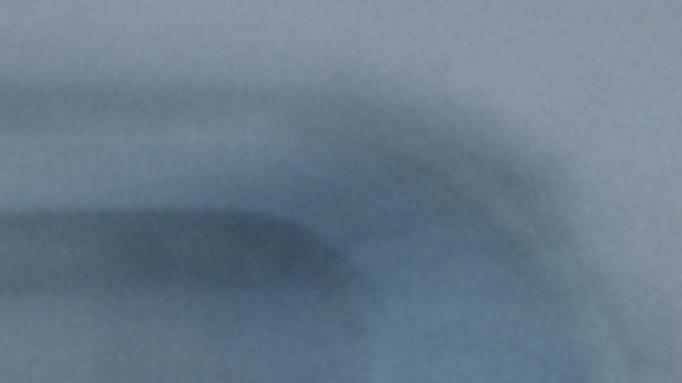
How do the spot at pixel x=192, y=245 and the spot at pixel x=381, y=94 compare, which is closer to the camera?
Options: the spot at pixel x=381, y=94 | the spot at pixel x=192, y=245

the spot at pixel x=381, y=94

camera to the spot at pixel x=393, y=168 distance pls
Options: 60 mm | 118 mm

118 mm

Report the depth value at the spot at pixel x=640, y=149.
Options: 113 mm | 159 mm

113 mm

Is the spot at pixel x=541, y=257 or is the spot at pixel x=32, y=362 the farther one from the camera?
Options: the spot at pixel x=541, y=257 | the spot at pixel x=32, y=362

the spot at pixel x=32, y=362

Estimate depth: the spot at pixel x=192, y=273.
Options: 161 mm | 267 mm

161 mm

